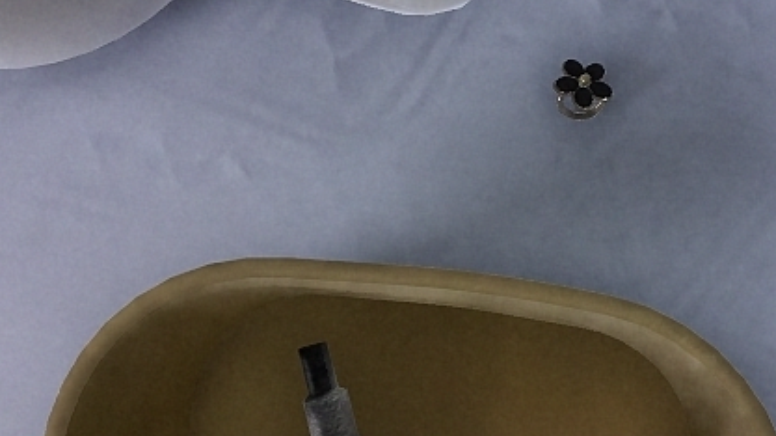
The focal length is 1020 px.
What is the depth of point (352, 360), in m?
0.212
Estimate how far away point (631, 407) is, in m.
0.212
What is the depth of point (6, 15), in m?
0.169
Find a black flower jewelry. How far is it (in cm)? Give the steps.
Location: (585, 101)
Opposite edges: (555, 90), (611, 90)
Size in the image = 611 − 555 = 56 px
Physical size ≈ 1.2 cm
Depth = focal length × physical size ÷ size in the image = 1020 × 1.2 ÷ 56 = 21.9 cm
